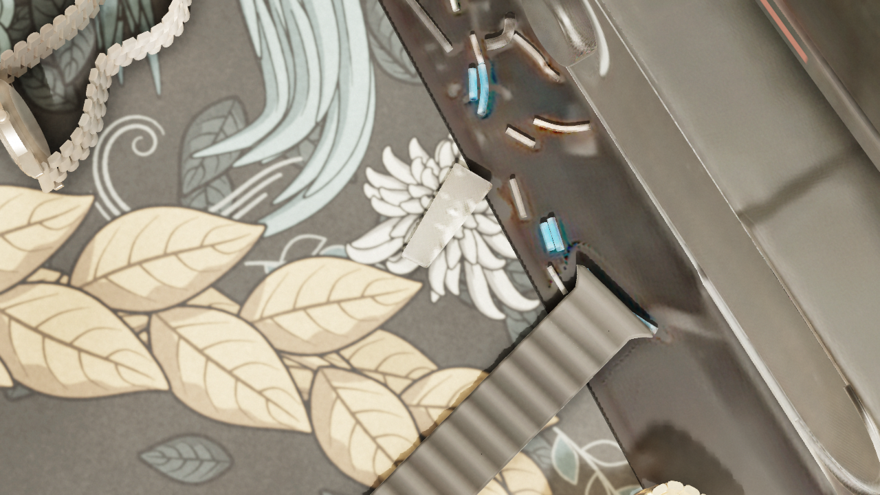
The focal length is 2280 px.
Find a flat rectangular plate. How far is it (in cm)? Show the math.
Pixel: (457, 210)
Edge pixels: (420, 265), (474, 173)
Span in pixels = sqrt((474 - 420)^2 + (265 - 173)^2) = 107 px
True span: about 3.2 cm
Depth = focal length * true span / span in pixels = 2280 * 3.2 / 107 = 68.2 cm
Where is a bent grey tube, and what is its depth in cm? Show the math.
Pixel: (499, 42)
Edge pixels: (488, 50), (515, 22)
Span in pixels = sqrt((515 - 488)^2 + (50 - 22)^2) = 39 px
True span: about 1.2 cm
Depth = focal length * true span / span in pixels = 2280 * 1.2 / 39 = 70.2 cm
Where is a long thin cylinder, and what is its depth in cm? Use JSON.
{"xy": [424, 16], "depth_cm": 67.1}
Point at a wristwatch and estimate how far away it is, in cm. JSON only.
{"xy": [26, 132], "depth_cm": 62.5}
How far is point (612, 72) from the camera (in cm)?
62.8
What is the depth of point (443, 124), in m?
0.663
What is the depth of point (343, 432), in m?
0.639
